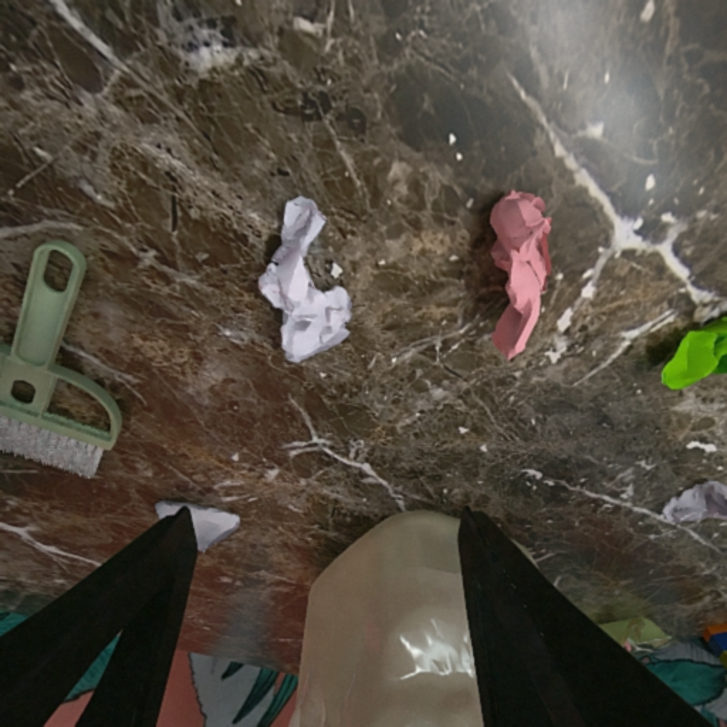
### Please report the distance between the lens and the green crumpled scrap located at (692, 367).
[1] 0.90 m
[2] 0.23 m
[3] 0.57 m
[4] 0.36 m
[2] 0.23 m

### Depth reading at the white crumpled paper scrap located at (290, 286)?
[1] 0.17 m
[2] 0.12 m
[1] 0.17 m

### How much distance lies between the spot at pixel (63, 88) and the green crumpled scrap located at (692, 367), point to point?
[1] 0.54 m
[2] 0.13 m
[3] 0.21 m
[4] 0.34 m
[4] 0.34 m

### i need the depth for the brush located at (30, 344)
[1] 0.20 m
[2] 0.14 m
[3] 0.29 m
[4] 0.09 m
[1] 0.20 m

